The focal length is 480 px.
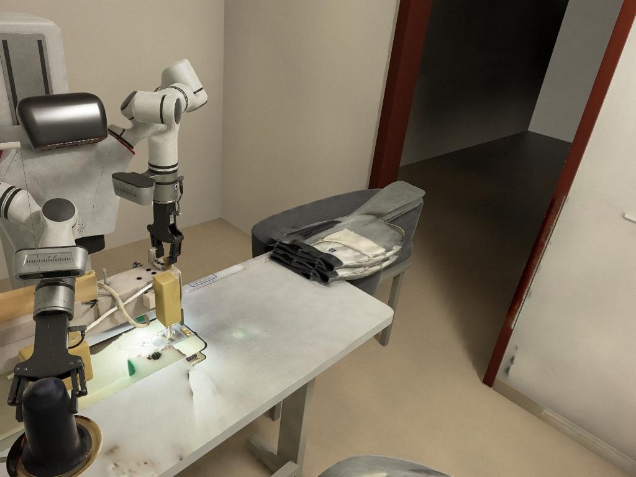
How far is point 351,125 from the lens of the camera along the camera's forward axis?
2514mm

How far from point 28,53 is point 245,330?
0.86m

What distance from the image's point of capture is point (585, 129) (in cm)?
174.0

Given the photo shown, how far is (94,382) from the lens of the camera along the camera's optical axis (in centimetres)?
106.7

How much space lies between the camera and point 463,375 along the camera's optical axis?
239.6 cm

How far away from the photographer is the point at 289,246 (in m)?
1.62

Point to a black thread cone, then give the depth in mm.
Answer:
(51, 453), 682 mm

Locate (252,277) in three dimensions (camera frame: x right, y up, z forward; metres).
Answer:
(-0.204, -0.121, 1.505)

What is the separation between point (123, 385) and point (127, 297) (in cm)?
20.9

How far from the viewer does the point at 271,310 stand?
4.486ft

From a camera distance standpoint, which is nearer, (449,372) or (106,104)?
(449,372)

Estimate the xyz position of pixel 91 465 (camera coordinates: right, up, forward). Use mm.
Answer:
(-419, -420, 893)

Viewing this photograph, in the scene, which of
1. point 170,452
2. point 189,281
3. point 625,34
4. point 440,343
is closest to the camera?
point 170,452

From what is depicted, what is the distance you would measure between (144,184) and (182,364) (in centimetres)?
46.7

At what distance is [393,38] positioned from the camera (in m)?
2.21

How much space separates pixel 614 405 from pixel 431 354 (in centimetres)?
82.7

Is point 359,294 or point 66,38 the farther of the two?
point 66,38

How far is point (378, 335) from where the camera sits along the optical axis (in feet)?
8.54
